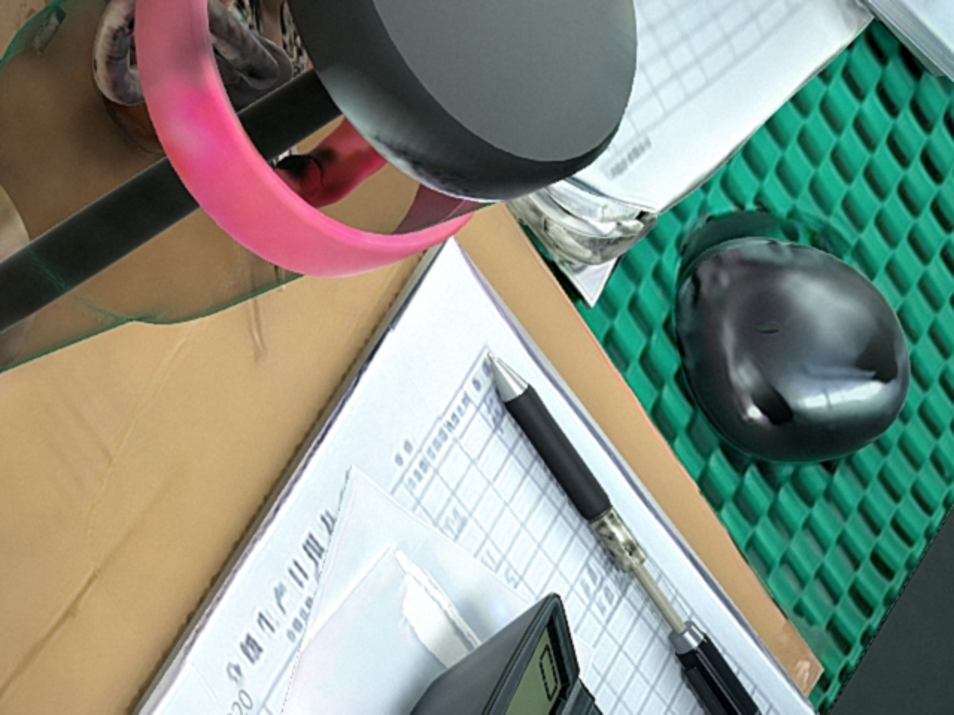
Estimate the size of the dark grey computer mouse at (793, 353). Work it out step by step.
Real size ~ 6.9 cm
Opposite edges: (770, 238), (815, 461)
Size in pixels = sqrt((815 - 770)**2 + (461 - 238)**2) = 227 px
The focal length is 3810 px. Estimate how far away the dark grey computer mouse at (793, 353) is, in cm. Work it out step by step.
Distance from the camera = focal length * real size / size in pixels = 3810 * 6.9 / 227 = 115.8 cm
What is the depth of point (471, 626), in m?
1.019
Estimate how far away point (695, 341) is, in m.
1.137
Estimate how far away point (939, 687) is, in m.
2.499
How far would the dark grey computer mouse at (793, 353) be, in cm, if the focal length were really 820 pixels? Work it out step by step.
Distance from the camera = focal length * real size / size in pixels = 820 * 6.9 / 227 = 24.9 cm
